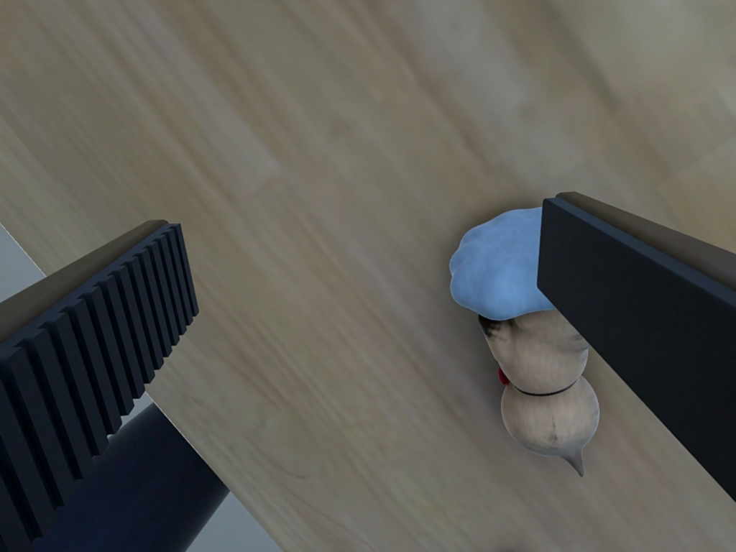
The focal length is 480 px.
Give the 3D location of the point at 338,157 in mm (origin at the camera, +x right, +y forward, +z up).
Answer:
(-15, 252, 62)

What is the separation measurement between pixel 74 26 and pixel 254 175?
0.13 metres

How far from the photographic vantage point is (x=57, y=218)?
12.30 inches

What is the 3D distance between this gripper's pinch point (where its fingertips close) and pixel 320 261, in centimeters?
16.0

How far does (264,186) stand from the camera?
0.879ft

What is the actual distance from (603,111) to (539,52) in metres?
0.04

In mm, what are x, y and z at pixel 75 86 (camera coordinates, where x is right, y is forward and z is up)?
(-171, 280, 111)

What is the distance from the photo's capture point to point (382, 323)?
274mm

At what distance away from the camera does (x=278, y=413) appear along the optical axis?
12.32 inches

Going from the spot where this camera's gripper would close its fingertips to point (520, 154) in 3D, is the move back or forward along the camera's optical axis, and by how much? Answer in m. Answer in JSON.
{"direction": "forward", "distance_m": 0.114}

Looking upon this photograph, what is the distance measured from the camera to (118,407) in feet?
0.23

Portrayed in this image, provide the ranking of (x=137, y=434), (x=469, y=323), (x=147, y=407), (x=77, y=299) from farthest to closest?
1. (x=147, y=407)
2. (x=137, y=434)
3. (x=469, y=323)
4. (x=77, y=299)

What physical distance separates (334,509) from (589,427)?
187 millimetres

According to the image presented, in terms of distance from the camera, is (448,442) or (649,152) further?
(448,442)

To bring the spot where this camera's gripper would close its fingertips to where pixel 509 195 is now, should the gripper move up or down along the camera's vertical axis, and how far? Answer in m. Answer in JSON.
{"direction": "up", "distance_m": 0.030}

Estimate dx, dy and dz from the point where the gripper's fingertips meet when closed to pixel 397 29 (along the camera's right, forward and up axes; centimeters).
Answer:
(1.5, 11.2, 10.8)

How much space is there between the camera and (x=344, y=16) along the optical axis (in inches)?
9.08

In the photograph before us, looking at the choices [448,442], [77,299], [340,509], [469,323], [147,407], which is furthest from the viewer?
[147,407]

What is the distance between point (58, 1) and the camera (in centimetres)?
26.7

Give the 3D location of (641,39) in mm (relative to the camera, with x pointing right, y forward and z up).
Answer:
(116, 203, 100)

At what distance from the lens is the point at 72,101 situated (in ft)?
0.93

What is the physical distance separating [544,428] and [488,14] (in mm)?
186

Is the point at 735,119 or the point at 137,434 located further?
the point at 137,434

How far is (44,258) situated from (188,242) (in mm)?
116

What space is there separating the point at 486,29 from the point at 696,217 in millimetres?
127

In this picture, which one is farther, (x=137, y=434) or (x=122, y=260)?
(x=137, y=434)

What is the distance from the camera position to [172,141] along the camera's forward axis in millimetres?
274
